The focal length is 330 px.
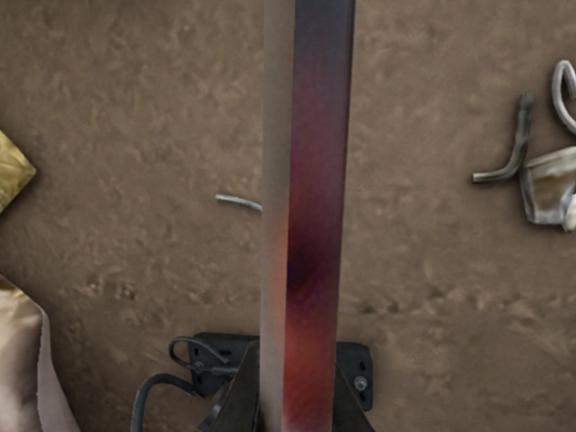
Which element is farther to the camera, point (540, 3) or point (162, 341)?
point (162, 341)

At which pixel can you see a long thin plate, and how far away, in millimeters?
[293, 19], 43 millimeters

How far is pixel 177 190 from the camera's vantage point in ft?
1.134

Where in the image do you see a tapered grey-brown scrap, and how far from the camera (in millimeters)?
(544, 187), 266 millimeters

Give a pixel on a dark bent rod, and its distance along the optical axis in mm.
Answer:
(520,137), 268 mm

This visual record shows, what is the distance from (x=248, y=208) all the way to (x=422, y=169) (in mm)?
168

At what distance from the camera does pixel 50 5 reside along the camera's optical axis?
0.334m

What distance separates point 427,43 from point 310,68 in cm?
28.5

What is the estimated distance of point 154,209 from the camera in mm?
355

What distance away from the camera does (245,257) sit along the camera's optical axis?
0.345 m

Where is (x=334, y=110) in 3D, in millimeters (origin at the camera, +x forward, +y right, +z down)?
(46, 6, -15)

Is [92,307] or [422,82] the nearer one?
[422,82]

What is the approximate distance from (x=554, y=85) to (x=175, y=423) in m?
0.527

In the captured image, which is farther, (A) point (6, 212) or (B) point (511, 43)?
(A) point (6, 212)

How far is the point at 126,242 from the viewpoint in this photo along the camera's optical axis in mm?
371

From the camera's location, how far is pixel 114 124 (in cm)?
34.5

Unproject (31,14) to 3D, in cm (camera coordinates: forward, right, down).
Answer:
(34.0, -27.2, -21.4)

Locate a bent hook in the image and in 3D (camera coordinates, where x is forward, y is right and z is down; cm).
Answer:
(566, 117), at (26.0, 21.5, -7.6)

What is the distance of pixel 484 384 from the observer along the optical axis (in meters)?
0.321

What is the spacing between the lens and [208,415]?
0.226 m

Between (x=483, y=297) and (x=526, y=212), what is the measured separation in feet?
0.278
